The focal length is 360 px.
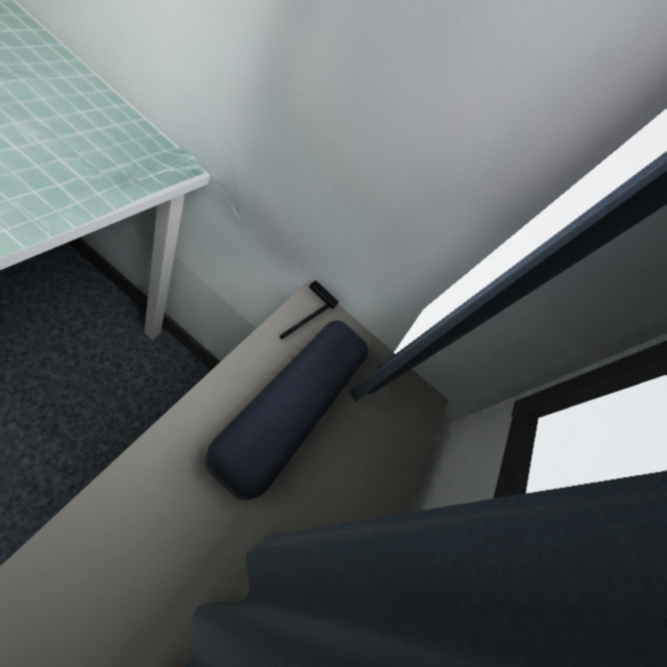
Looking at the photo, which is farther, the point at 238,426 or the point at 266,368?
the point at 266,368

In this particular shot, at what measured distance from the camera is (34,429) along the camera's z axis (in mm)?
1040

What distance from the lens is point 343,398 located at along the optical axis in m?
0.708

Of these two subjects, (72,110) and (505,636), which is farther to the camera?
(72,110)

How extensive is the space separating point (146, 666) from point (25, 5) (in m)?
1.255

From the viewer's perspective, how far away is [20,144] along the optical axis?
62.2 cm

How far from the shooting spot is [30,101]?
2.209 ft

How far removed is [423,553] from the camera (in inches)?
7.83

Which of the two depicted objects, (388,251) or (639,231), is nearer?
(639,231)

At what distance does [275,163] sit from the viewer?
2.304ft

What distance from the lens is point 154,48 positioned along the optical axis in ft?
2.261

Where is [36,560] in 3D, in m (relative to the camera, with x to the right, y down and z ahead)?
(-0.340, 0.260, 0.412)

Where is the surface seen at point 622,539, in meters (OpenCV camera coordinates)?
(0.097, 0.069, 0.121)

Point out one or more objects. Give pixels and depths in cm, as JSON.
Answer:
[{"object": "dark case", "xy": [270, 428], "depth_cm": 52.3}]

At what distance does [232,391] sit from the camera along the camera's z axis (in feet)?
2.012

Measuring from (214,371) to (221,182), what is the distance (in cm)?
44.6

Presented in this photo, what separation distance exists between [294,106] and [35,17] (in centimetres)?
69.0

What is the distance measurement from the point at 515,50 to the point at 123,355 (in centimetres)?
131.8
